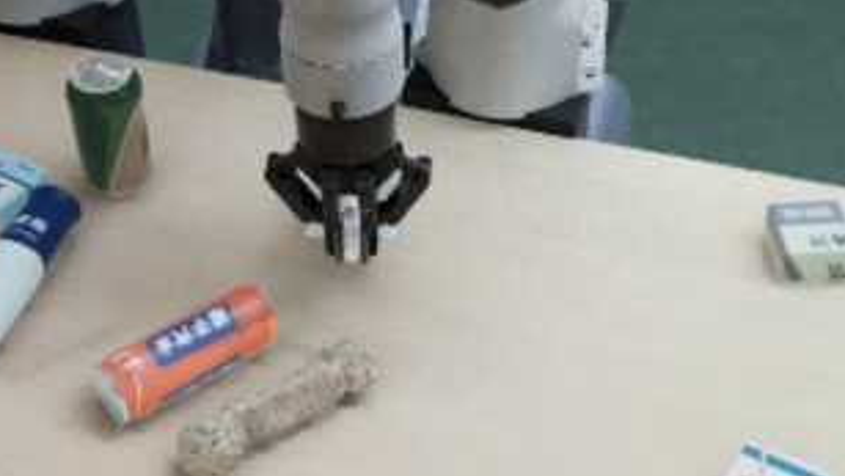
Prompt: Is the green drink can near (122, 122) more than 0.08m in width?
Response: no

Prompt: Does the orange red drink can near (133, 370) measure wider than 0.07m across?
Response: no

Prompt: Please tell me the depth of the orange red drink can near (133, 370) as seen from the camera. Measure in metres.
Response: Estimated at 1.22m.

